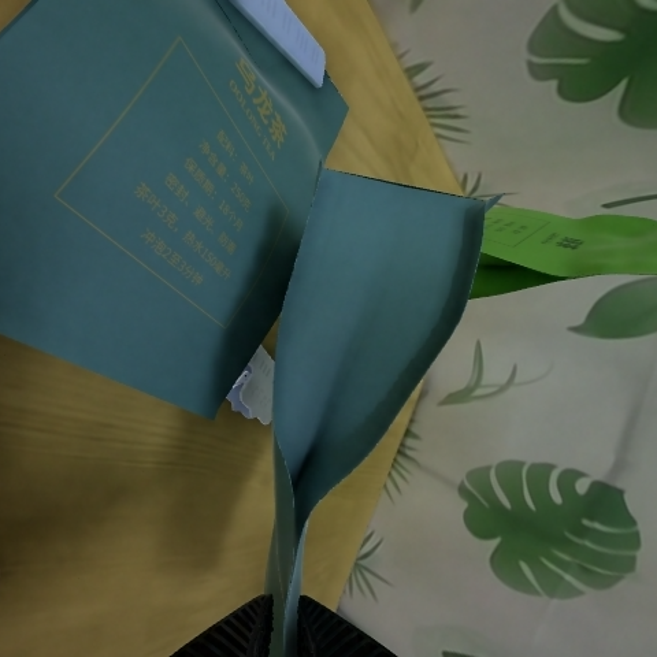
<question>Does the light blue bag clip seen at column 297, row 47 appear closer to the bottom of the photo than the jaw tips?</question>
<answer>No.</answer>
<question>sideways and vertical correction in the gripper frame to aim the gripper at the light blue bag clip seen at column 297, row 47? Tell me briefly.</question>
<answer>It's 0.9 centimeters to the right and 26.6 centimeters up.</answer>
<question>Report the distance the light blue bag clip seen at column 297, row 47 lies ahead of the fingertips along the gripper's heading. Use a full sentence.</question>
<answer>The along-axis distance from the fingertips to the light blue bag clip seen at column 297, row 47 works out to 6.8 centimeters.</answer>
